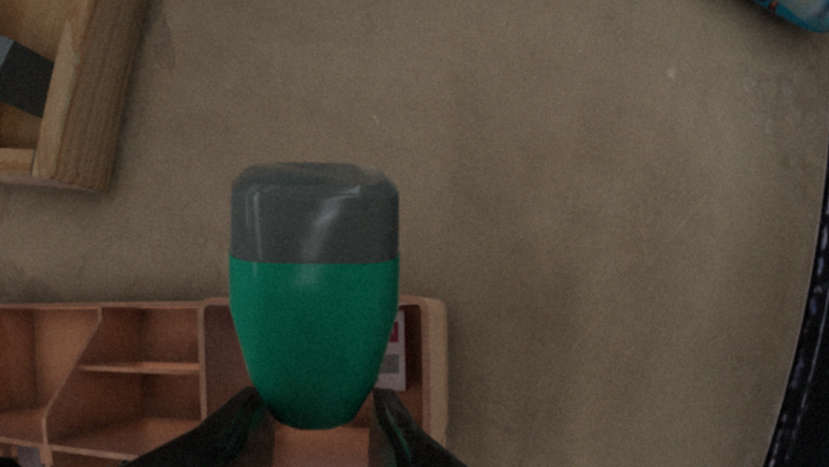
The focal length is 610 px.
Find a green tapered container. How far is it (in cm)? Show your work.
Pixel: (330, 350)
Edge pixels: (229, 296), (398, 296)
Apparent size = 398 - 229 = 169 px
Physical size ≈ 3.3 cm
Depth = focal length * physical size / apparent size = 610 * 3.3 / 169 = 11.9 cm
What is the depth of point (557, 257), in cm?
27.9
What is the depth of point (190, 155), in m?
0.32
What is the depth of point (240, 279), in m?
0.11
